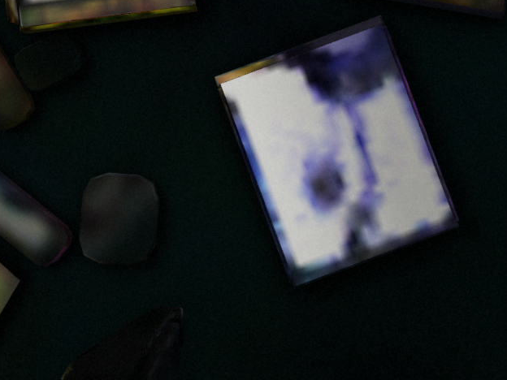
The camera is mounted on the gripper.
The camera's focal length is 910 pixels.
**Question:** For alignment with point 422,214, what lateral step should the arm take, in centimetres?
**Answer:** right by 1.1

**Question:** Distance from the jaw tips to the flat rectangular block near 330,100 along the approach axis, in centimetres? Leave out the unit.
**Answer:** 3.2

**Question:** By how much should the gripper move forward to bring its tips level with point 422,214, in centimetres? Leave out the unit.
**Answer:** 2.4

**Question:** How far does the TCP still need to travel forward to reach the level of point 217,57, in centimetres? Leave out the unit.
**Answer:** 4.0

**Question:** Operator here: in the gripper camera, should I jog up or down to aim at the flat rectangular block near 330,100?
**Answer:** up

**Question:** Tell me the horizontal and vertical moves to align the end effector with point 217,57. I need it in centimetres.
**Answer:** left by 2.0, up by 1.8

